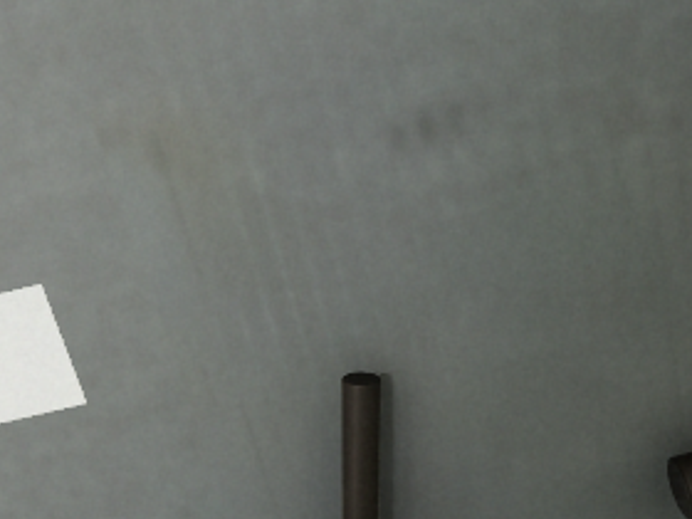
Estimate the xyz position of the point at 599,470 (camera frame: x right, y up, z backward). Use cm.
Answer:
(2.0, -1.7, -6.8)

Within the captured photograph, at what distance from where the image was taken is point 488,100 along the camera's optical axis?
2.40 inches

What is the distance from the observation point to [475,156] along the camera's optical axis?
6.2cm

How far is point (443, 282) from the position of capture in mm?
64

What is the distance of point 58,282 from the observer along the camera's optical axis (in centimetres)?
6.4

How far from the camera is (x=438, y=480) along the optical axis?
0.07 metres

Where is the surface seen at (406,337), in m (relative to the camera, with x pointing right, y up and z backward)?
(0.005, -0.006, -0.065)

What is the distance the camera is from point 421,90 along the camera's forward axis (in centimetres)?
6.1

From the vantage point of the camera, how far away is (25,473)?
67mm

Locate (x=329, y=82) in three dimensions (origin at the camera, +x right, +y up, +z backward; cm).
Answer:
(-0.1, 1.2, -6.1)

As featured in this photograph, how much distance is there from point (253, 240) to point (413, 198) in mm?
12

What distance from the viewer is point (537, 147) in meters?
0.06

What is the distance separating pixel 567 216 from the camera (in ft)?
0.21
